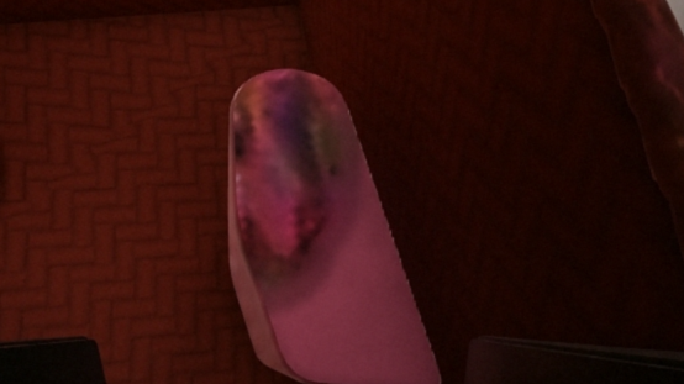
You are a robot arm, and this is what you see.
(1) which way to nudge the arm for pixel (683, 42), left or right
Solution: right
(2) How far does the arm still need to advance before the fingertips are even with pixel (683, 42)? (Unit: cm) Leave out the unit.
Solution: 1.3
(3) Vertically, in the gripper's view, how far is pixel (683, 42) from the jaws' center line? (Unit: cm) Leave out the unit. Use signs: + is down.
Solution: -4.7
